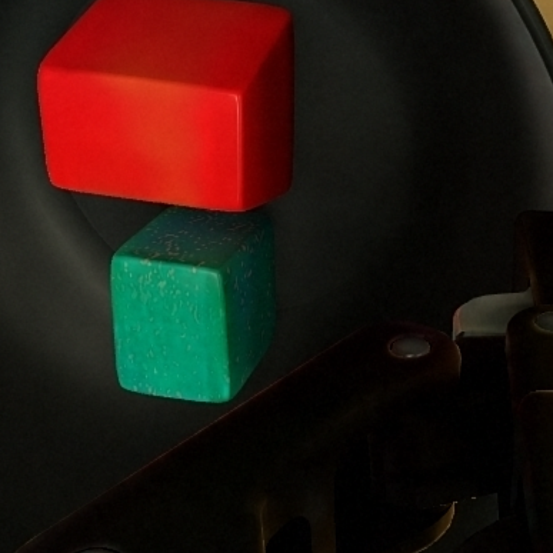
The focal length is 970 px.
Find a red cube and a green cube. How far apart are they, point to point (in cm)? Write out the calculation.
Red cube: at (213, 136), depth ≈ 17.7 cm
Green cube: at (219, 332), depth ≈ 19.8 cm
Difference across the image ≈ 3.6 cm
Depth difference = 19.8 - 17.7 = 2.1 cm
Straight-line distance = √(difference across the image² + depth difference²) = √(3.6² + 2.1²) = 4.2 cm
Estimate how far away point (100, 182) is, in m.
0.185
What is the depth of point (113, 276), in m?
0.195
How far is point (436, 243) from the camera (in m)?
0.214
